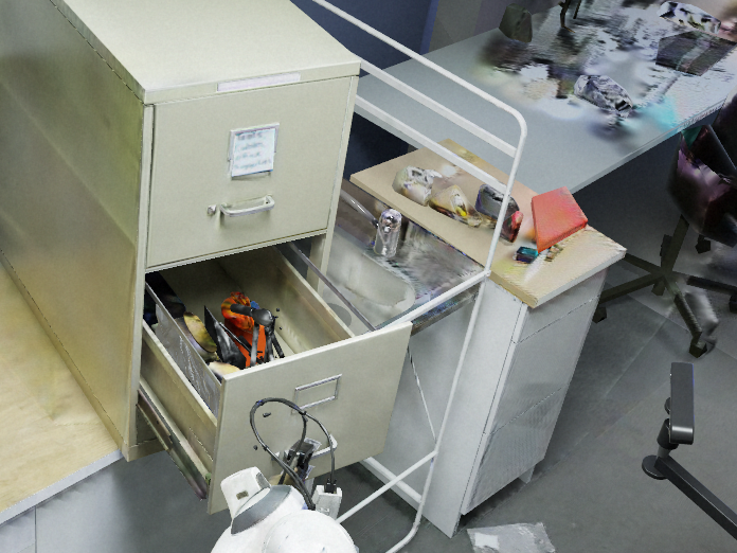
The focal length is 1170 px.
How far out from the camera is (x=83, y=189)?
2.07 metres

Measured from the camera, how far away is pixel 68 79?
2.01 metres

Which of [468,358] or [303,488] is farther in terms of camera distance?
[468,358]

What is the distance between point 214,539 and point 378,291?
70.5 centimetres

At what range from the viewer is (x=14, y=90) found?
2.26 metres

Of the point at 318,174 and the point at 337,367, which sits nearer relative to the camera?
the point at 337,367

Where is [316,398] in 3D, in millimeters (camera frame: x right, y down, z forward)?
(-86, 201, 1930)

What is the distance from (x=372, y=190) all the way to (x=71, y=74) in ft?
4.05

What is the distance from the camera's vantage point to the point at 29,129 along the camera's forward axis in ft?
7.36

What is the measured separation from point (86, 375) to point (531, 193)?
1.43 metres

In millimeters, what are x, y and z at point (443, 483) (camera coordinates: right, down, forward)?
(212, 588, 3315)

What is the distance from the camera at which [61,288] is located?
2.29 metres

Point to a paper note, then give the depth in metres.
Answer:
[258,152], 1.927 metres

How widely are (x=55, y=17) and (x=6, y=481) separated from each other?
81.4 cm

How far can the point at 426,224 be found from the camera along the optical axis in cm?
301.9

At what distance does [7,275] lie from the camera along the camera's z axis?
2.58 metres

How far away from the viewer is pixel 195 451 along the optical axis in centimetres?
197.7

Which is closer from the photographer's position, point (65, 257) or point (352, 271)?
point (65, 257)
